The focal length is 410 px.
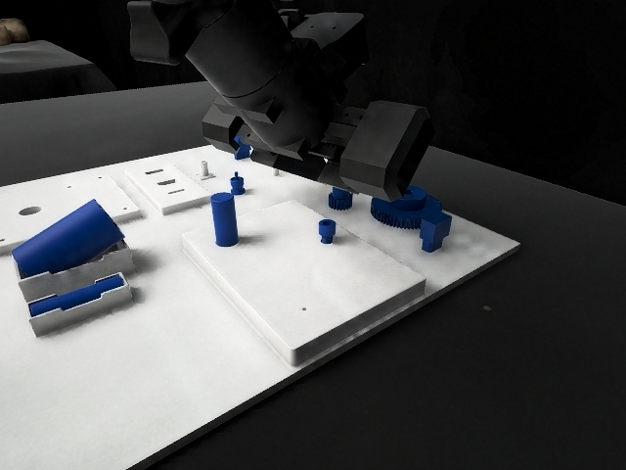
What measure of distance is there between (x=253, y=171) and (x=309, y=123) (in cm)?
19.9

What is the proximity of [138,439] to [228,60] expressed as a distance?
0.189m

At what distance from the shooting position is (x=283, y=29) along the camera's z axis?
0.234 m

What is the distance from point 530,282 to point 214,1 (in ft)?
0.870

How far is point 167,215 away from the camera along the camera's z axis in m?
0.370

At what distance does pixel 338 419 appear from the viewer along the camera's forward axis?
0.198 m

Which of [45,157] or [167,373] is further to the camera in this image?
[45,157]

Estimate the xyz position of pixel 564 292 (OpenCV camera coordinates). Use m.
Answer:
(0.172, 0.039, 0.283)

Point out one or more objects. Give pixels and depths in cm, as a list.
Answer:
- thin blue rod [83,296]: 25.0 cm
- blue peg [221,203]: 28.1 cm
- thick blue cylinder [82,226]: 26.7 cm

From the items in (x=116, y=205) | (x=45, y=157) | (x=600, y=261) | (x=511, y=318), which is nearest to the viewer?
(x=511, y=318)

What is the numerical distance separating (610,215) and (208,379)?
381 mm

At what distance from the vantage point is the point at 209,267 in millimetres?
280

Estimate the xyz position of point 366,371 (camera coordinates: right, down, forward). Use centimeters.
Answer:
(2.9, 7.4, 22.3)

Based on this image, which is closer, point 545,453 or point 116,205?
point 545,453

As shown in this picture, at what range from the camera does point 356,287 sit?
25.6 centimetres

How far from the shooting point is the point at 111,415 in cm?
19.3

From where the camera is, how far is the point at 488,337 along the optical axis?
0.806 feet

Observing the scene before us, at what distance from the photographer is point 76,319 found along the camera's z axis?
0.248m
